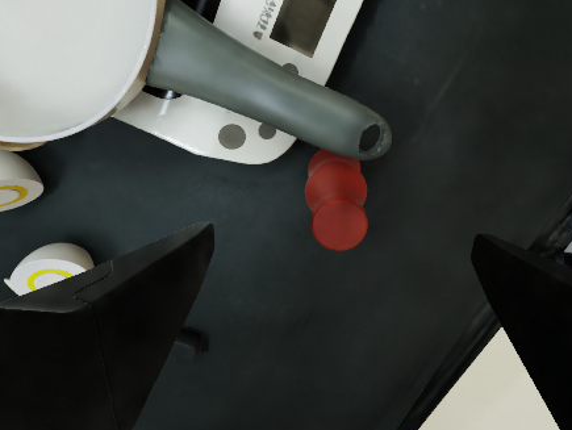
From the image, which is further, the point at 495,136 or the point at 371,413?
the point at 371,413

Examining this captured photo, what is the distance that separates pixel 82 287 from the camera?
69 millimetres

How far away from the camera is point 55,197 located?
215 millimetres

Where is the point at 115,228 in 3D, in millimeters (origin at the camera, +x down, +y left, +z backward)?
(4, 106, -220)

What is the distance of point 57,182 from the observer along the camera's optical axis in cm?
21.0

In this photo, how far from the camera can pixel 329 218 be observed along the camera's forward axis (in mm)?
117

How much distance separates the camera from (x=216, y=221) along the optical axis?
0.687 feet

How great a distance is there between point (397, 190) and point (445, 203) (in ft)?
0.099

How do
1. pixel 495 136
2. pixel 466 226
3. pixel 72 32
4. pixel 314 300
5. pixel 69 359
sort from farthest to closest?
pixel 314 300 → pixel 466 226 → pixel 495 136 → pixel 72 32 → pixel 69 359

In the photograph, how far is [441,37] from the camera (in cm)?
14.7

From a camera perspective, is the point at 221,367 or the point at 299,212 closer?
the point at 299,212

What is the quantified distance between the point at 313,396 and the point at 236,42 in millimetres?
251

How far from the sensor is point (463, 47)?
148 millimetres

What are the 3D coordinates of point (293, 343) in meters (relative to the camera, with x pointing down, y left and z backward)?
(0.086, -0.009, -0.244)

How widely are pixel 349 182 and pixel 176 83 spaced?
0.256 feet

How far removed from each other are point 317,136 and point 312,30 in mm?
58

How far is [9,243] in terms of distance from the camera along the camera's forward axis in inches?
9.22
